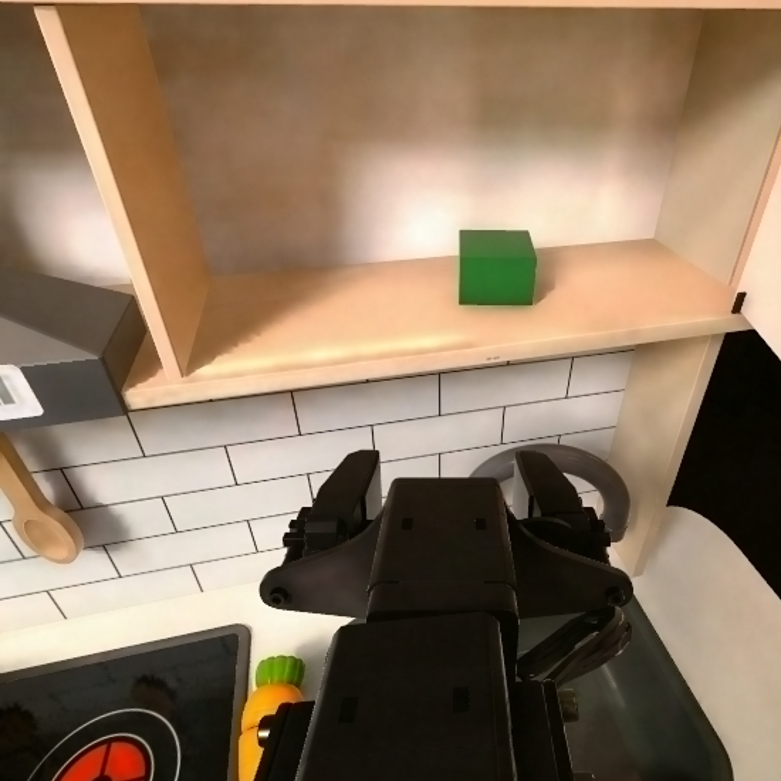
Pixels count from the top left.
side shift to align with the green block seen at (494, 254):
0.9 inches to the right
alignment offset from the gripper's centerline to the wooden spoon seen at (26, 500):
9.9 inches to the left, then 2.9 inches down
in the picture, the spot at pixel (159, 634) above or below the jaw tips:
below
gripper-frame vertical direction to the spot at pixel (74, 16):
up
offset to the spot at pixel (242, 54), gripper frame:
3.7 inches to the left, then 6.2 inches up, then 4.2 inches forward
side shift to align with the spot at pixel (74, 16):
4.3 inches to the left
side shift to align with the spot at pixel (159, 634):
8.6 inches to the left
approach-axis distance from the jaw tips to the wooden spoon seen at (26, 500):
3.6 inches
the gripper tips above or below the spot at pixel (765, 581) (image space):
above
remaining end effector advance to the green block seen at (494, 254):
3.4 inches
